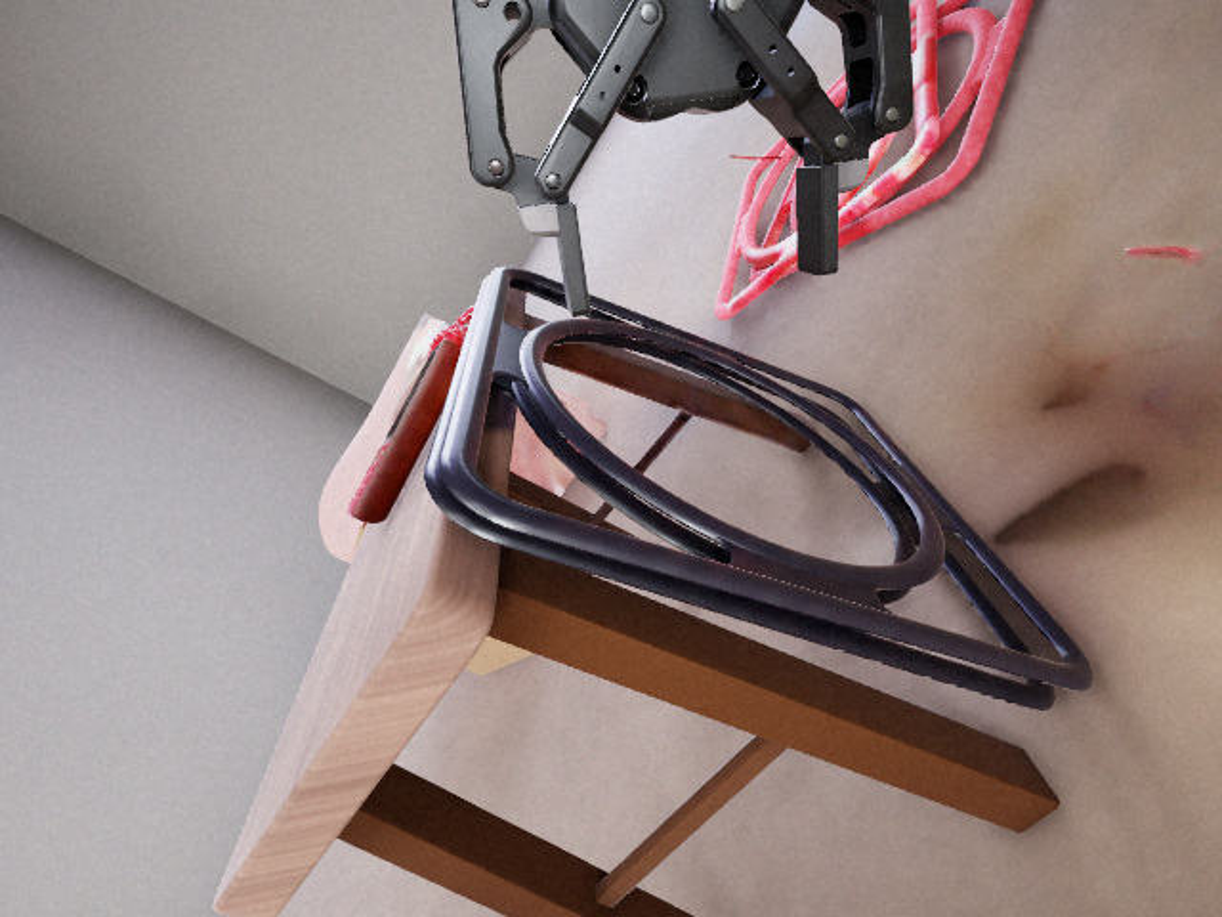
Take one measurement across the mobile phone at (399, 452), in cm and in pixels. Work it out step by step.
True span ~ 11.9 cm
Edge pixels: (362, 521), (458, 344)
Span in the image = sqrt((458 - 362)**2 + (521 - 344)**2) = 201 px
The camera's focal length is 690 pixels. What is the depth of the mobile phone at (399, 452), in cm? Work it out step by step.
Depth = focal length * true span / span in the image = 690 * 11.9 / 201 = 40.9 cm
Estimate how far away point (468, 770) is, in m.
0.946
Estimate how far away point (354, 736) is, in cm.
23.8
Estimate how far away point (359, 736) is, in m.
0.238
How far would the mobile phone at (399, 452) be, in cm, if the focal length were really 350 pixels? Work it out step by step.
Depth = focal length * true span / span in the image = 350 * 11.9 / 201 = 20.7 cm
